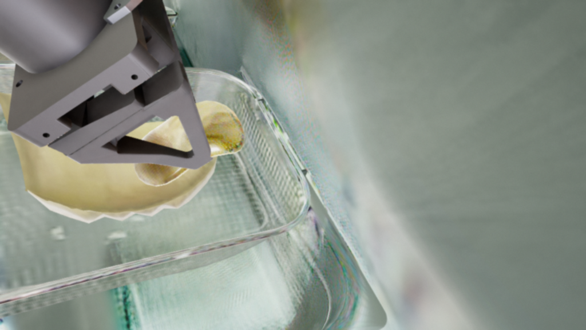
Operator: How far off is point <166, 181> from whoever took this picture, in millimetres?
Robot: 243
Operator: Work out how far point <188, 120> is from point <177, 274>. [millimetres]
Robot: 270
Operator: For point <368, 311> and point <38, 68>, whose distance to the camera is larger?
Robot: point <368, 311>
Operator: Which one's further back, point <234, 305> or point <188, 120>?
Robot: point <234, 305>
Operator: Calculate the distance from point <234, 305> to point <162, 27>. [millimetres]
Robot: 306
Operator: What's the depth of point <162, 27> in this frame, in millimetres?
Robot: 192
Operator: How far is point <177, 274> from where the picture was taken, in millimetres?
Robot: 415
